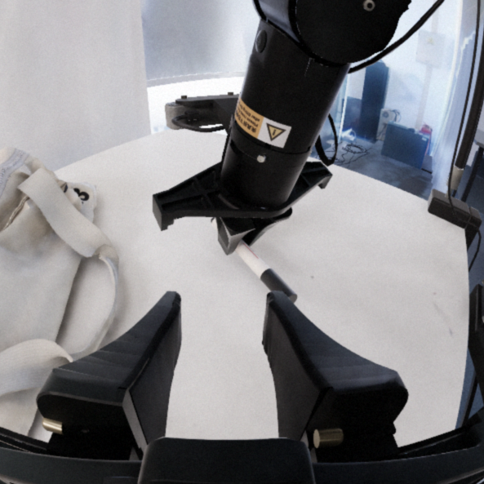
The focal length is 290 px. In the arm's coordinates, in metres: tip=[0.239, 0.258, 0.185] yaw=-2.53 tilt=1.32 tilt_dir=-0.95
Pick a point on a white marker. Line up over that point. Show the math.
White marker: at (243, 247)
Going straight down, the gripper lands at: (221, 402)
Gap right in the image ≈ 0.018 m
Gap up in the image ≈ 0.137 m
Image right, in the arm's axes = (cos(yaw), sin(yaw)) = (cos(-2.53), sin(-2.53)) = (-0.819, -0.574)
Image up, in the arm's axes = (-sin(yaw), cos(yaw)) = (0.574, -0.819)
Move = gap right × image right + gap up × image up = 0.018 × (-0.819, -0.574) + 0.137 × (0.574, -0.819) = (0.064, -0.123) m
New position = tip + move = (0.239, 0.258) + (0.064, -0.123) = (0.303, 0.135) m
Length of the move = √(0.064² + (-0.123)²) = 0.139 m
Lined up already (within 0.02 m)? 0.139 ≥ 0.02, so no
